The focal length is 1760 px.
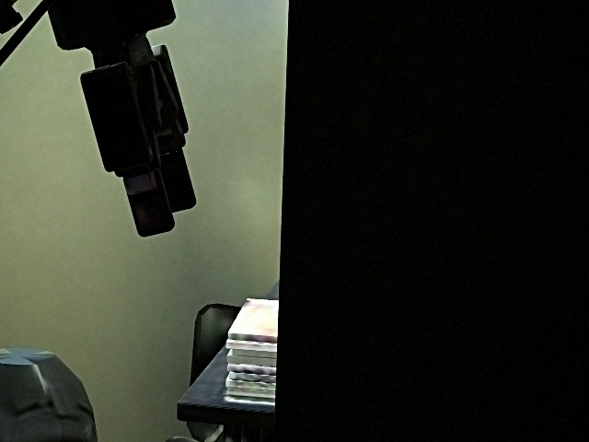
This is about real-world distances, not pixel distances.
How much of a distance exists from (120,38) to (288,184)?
42.1 cm

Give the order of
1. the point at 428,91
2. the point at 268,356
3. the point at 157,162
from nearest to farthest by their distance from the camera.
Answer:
1. the point at 428,91
2. the point at 157,162
3. the point at 268,356

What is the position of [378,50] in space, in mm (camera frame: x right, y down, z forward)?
(30, -60, 621)

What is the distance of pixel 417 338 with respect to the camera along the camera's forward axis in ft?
2.10

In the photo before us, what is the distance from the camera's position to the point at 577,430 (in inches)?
25.12

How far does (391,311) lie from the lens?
639 mm

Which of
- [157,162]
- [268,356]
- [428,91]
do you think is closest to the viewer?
[428,91]

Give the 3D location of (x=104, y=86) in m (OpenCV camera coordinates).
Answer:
(-0.108, -0.077, 1.003)

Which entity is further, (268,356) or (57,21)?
(268,356)

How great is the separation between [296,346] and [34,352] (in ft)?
6.17

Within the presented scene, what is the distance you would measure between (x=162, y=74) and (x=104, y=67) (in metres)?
0.08

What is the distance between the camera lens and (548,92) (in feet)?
2.02

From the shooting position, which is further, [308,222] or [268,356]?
[268,356]

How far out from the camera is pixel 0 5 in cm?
96.1

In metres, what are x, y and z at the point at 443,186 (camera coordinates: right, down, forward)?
(0.053, -0.012, 0.627)

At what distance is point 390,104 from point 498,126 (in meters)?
0.04

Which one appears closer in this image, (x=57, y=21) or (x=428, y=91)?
(x=428, y=91)

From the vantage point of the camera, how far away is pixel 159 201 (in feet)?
3.41

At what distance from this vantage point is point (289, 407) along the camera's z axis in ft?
2.14

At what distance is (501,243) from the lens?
62.8cm

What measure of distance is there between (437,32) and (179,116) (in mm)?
531

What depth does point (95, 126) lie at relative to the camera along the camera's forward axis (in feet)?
3.31

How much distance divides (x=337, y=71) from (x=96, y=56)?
0.43 meters
